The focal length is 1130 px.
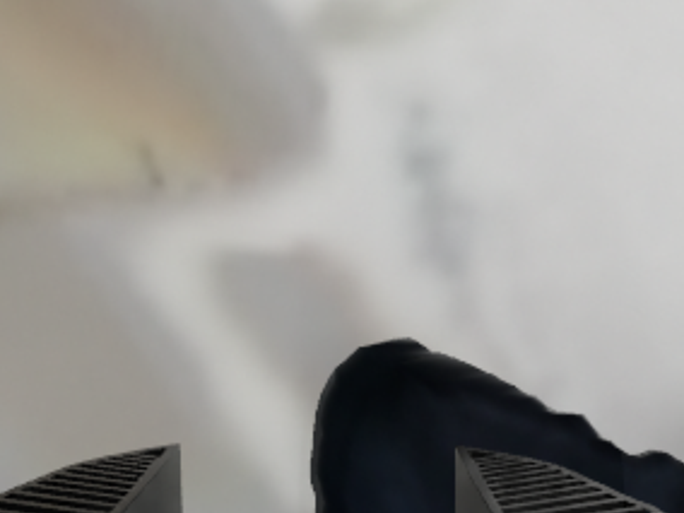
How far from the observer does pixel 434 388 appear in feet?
0.651

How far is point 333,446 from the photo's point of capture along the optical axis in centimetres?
22.0

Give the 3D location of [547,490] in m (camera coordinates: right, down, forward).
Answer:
(0.030, 0.034, 0.161)

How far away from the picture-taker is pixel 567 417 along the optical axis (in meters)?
0.186

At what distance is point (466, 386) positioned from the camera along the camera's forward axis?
0.639ft

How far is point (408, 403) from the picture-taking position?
0.204m

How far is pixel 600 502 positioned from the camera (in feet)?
0.501

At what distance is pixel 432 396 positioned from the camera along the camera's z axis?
0.653 ft

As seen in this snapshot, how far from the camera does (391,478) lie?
0.686 feet

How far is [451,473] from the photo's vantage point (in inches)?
7.80
